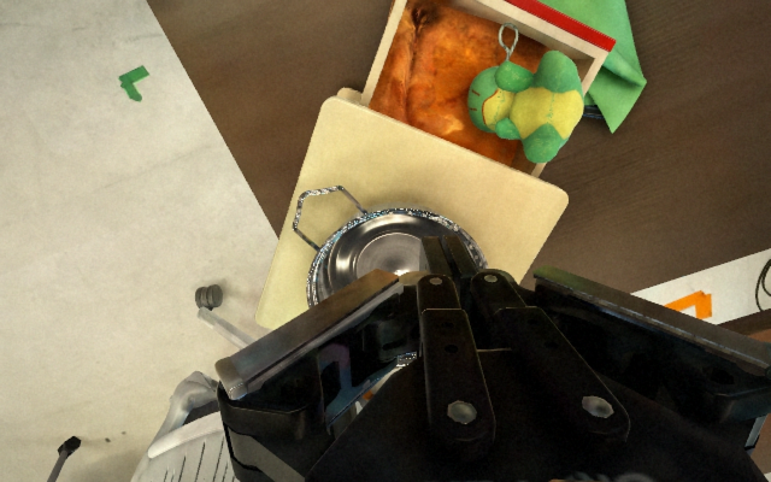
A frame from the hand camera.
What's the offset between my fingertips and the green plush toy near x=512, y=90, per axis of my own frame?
Right 1.8 inches / up 2.5 inches / forward 2.6 inches
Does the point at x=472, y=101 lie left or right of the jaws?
Right
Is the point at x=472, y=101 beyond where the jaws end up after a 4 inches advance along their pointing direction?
No
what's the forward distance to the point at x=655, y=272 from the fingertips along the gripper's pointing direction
~6.7 inches
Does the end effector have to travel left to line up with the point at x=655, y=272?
No
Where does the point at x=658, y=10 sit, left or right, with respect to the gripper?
Right
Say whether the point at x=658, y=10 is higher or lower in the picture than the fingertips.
Higher
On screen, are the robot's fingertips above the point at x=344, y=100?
No
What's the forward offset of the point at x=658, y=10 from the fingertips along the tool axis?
~6.6 inches
